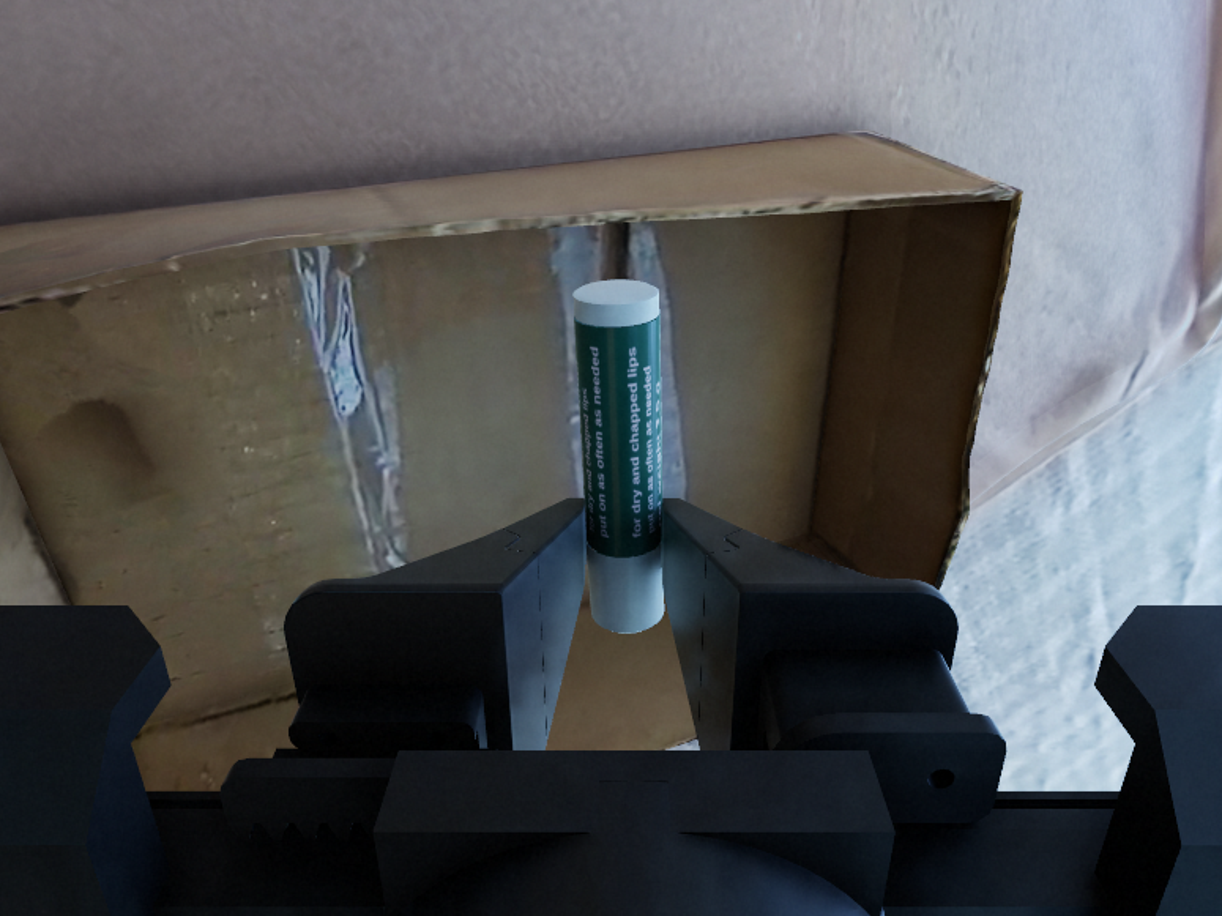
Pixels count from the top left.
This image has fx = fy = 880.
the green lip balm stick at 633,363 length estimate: 5.5 centimetres
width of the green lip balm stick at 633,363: 1.6 centimetres
